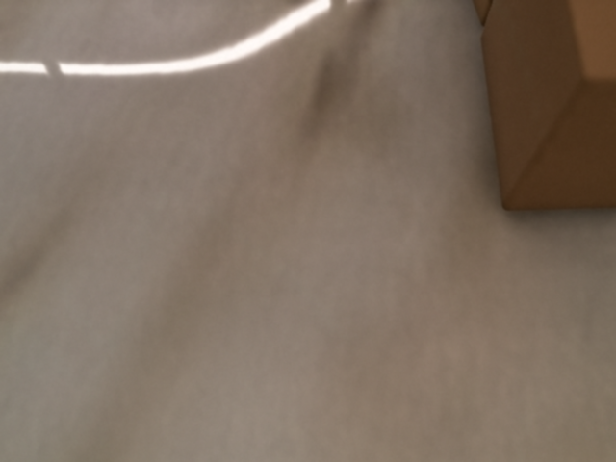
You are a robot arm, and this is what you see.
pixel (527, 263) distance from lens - 150 millimetres
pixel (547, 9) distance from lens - 125 millimetres
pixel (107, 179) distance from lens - 160 millimetres
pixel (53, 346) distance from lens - 142 millimetres
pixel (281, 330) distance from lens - 143 millimetres
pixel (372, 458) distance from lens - 131 millimetres
